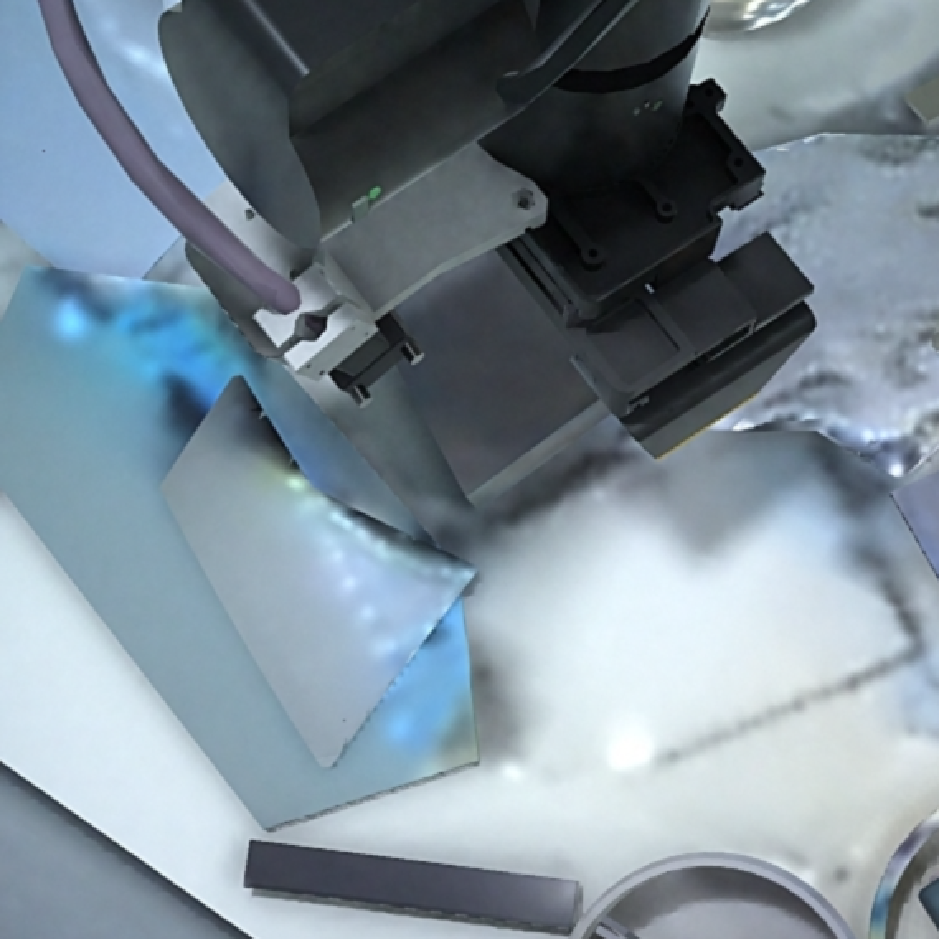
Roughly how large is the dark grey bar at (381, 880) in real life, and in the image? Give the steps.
True size ≈ 9.8 cm
Edge pixels: (245, 863), (577, 905)
Apparent size = √((577 - 245)² + (905 - 863)²) = 335 px
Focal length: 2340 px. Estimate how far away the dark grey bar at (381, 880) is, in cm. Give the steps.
Depth = focal length × true size / apparent size = 2340 × 9.8 / 335 = 68.5 cm
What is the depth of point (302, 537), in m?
0.705
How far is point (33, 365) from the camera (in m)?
0.729
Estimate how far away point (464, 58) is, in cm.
47.1
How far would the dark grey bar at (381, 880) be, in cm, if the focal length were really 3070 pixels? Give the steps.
Depth = focal length × true size / apparent size = 3070 × 9.8 / 335 = 89.8 cm
